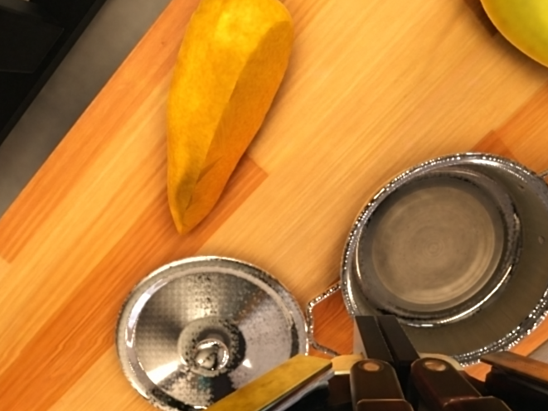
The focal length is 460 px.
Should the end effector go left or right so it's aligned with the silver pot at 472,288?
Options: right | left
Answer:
right
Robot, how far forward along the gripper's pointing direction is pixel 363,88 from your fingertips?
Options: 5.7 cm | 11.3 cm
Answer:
5.7 cm
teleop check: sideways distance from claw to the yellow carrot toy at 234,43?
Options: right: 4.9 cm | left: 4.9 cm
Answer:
left: 4.9 cm
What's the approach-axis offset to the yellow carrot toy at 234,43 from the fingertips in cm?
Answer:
1.4 cm.
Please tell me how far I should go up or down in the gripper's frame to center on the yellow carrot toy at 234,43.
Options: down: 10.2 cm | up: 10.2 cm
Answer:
up: 10.2 cm
